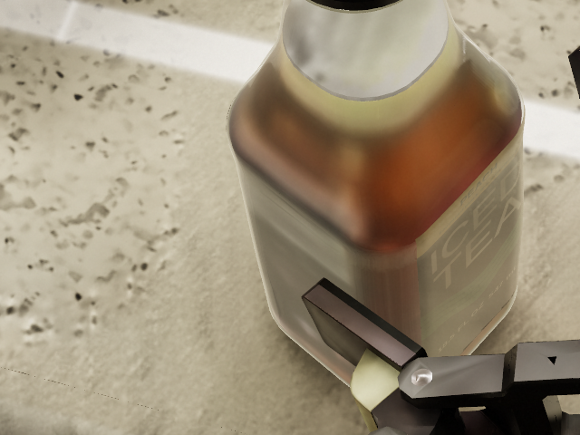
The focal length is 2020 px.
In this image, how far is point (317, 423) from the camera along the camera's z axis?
2.001ft

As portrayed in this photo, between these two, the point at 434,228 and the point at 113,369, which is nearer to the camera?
the point at 434,228

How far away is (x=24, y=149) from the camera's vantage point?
662 millimetres

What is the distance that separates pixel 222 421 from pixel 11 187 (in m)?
0.11

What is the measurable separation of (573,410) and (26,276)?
0.580 feet

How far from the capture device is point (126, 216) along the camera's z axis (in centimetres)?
64.7

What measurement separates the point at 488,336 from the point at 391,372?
0.518ft

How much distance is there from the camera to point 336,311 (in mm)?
476

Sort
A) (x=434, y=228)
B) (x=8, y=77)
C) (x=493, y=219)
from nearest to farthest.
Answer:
(x=434, y=228), (x=493, y=219), (x=8, y=77)

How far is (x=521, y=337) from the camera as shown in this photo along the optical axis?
24.26 inches

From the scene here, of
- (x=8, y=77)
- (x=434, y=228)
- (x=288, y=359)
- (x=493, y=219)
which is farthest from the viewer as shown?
(x=8, y=77)

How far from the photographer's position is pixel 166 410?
616mm

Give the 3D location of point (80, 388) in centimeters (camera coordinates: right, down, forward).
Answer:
(-6.5, 5.3, 62.2)

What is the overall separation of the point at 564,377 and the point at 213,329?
20.7cm

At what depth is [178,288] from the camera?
0.63 m

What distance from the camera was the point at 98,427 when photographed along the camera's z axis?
2.021 feet

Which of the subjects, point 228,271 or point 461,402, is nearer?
point 461,402

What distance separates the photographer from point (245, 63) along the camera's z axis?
0.67 m

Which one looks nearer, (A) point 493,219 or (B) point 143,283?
(A) point 493,219

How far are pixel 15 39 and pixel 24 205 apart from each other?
0.06 metres

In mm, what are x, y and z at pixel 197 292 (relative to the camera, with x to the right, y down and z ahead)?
(-29, 23, 633)

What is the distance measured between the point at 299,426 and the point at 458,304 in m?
0.07

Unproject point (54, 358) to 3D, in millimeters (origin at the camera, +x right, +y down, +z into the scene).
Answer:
(-73, 44, 627)
